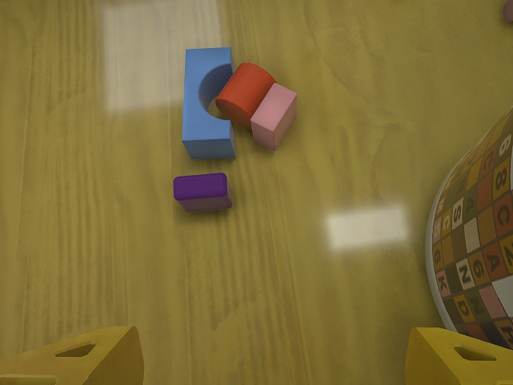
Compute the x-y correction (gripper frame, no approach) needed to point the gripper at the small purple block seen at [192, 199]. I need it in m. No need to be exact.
0.04 m to the left and 0.06 m down.
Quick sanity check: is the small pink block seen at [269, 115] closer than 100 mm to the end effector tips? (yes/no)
No.
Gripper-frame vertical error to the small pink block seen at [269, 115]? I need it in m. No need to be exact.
0.02 m down.
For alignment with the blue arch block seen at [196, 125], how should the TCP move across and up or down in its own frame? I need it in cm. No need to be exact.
4 cm to the left and 3 cm down.
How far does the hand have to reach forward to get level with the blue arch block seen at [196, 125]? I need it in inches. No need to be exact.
7 in.
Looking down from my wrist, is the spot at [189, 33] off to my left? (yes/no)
Yes.
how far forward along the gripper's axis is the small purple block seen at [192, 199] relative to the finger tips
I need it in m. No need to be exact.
0.16 m.
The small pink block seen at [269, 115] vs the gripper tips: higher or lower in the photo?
Higher.
